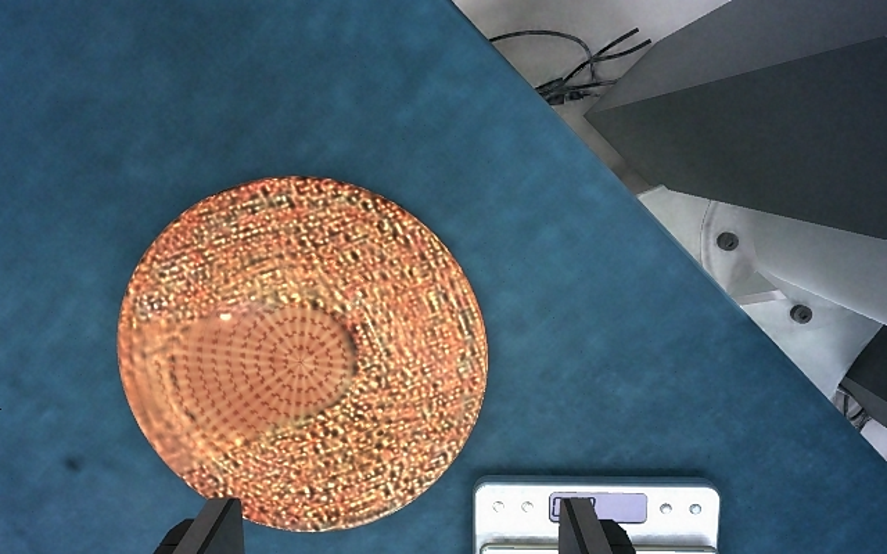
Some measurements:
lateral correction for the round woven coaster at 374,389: left: 18 mm
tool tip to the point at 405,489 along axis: 111 mm
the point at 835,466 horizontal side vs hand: right
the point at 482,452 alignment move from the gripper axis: right: 28 mm; down: 37 mm
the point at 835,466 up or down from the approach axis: down
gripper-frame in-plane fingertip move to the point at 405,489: left: 6 mm; down: 52 mm
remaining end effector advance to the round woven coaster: 112 mm
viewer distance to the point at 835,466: 290 mm
